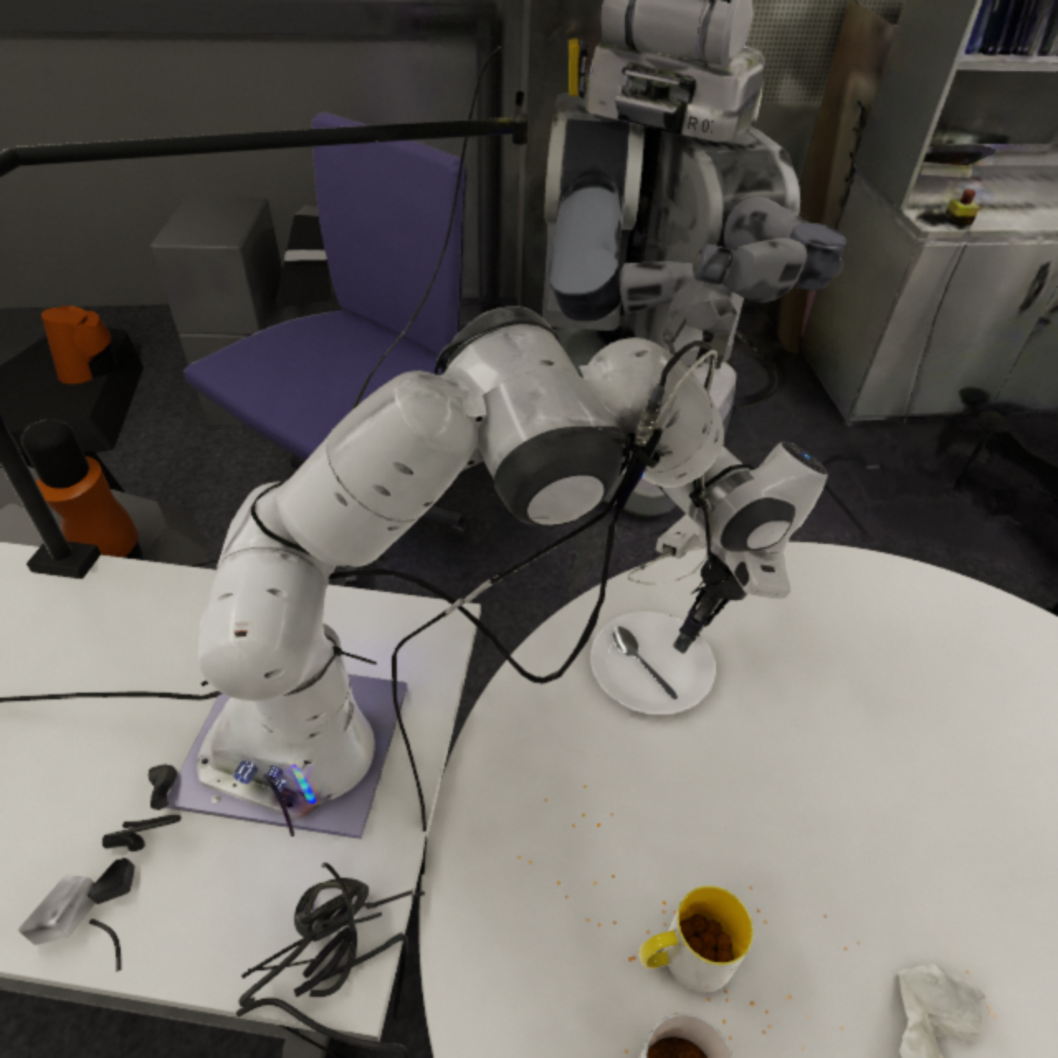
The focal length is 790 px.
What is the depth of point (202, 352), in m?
2.521
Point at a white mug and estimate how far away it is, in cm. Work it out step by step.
Position in the image: (698, 976)
Edge pixels: (674, 975), (740, 900)
Size in pixels = √((740 - 674)² + (975 - 900)²) = 100 px
Real size ≈ 11.6 cm
Distance = focal length × real size / size in pixels = 790 × 11.6 / 100 = 91.6 cm
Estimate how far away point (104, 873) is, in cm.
91.5
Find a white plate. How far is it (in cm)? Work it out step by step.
Position in the image: (609, 670)
Edge pixels: (590, 662), (715, 662)
Size in pixels = 715 - 590 = 125 px
Real size ≈ 19.1 cm
Distance = focal length × real size / size in pixels = 790 × 19.1 / 125 = 120.7 cm
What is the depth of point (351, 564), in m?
0.731
